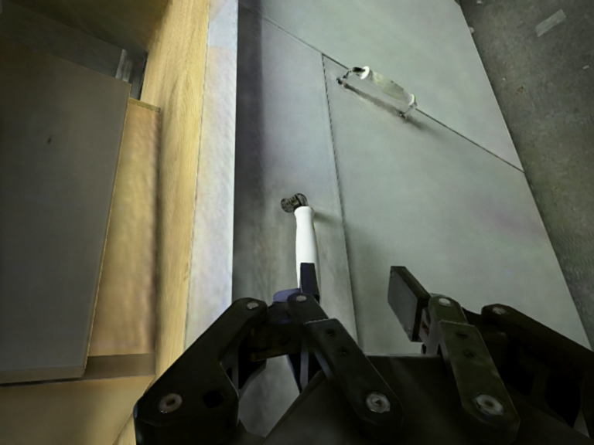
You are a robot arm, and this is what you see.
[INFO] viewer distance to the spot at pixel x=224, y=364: 3.7 inches.
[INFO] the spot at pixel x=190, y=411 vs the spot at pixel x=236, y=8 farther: The spot at pixel x=236, y=8.
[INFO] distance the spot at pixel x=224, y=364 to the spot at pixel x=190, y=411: 0.8 inches.
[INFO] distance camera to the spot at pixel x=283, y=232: 10.8 inches.
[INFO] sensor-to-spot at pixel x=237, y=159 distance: 10.8 inches.
